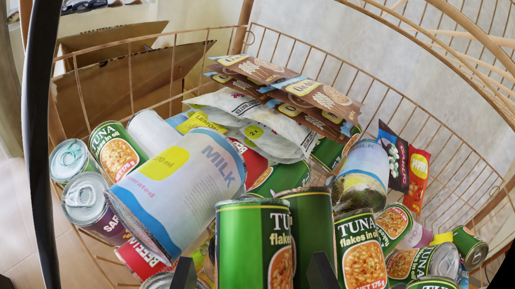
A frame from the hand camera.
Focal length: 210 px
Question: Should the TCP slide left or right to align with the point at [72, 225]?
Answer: From what I can see, left.

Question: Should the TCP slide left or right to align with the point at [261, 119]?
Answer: From what I can see, right.

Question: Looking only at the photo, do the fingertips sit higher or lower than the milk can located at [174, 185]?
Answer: The fingertips are lower in the photo.

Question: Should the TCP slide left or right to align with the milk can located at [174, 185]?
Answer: From what I can see, left.

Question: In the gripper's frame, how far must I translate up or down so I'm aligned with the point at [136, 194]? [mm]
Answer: It's 31mm up.

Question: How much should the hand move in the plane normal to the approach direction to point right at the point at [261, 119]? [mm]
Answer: The in-plane displacement from the gripper axis to the point at [261, 119] amounts to 17mm right and 56mm up.

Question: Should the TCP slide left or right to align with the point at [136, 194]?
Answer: From what I can see, left.

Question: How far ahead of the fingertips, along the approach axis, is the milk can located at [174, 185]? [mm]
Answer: Estimated 35mm.

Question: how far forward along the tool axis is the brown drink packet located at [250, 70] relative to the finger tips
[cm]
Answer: Close to 19.9cm.

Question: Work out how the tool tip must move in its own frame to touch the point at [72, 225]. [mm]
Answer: Move the gripper 153mm left, 17mm down and 22mm forward.

